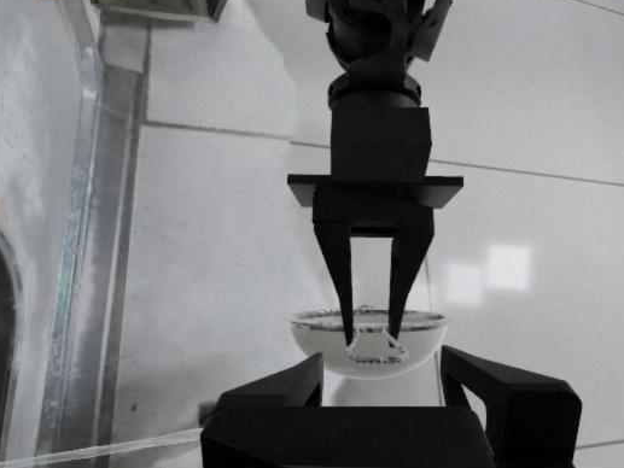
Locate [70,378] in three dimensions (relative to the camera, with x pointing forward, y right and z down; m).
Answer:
(0.492, -0.256, 0.157)

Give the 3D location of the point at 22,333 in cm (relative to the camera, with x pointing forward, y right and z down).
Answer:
(40.4, -24.8, 8.8)

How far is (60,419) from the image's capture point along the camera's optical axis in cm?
47.6

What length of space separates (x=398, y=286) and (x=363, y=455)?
160mm

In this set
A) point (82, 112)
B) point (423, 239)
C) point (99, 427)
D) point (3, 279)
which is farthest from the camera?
point (82, 112)

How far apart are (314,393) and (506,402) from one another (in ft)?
0.286

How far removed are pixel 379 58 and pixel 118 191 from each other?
42.3cm

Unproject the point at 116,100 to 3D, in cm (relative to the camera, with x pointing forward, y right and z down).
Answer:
(60.7, -25.0, -17.2)

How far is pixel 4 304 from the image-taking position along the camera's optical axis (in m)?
0.392

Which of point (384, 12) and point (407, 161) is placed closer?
point (407, 161)

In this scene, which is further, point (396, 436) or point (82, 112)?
point (82, 112)

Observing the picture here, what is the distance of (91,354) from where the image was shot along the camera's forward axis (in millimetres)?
504

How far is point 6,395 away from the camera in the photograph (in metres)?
0.382

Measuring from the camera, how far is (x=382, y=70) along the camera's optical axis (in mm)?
252

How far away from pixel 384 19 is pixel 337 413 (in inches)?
9.34

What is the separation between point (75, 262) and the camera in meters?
0.523

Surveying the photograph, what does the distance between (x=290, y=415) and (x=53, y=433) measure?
465mm

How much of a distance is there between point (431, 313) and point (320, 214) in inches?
8.74

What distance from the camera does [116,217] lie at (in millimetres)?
559

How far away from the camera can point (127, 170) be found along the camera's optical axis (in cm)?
58.1

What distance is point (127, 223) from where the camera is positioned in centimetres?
56.0

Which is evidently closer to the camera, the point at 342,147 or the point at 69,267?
the point at 342,147

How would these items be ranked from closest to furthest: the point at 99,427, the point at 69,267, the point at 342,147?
the point at 342,147 < the point at 99,427 < the point at 69,267
